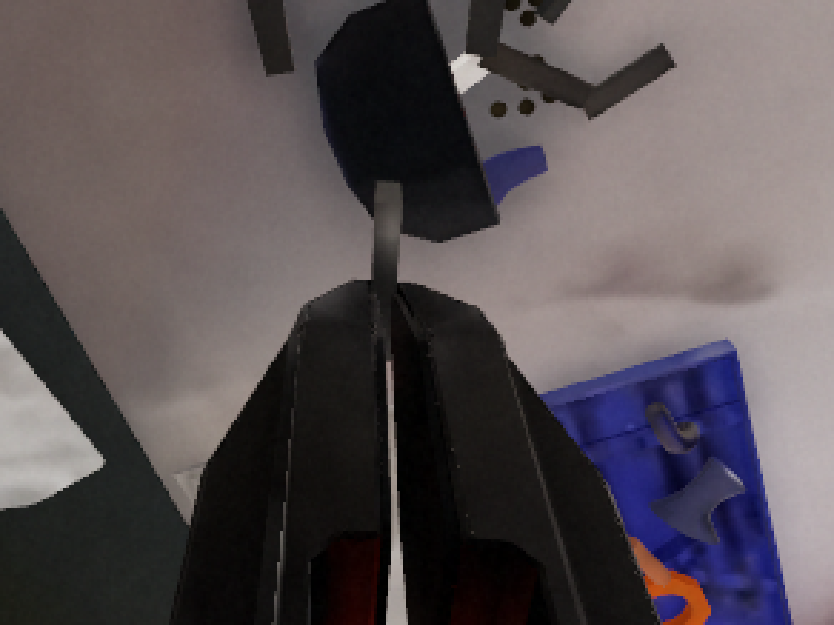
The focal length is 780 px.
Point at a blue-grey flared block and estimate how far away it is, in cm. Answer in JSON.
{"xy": [698, 517], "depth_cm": 20.5}
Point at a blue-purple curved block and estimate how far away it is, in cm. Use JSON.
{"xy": [501, 181], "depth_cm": 16.8}
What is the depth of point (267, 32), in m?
0.16
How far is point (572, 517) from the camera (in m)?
0.07
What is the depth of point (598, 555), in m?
0.06
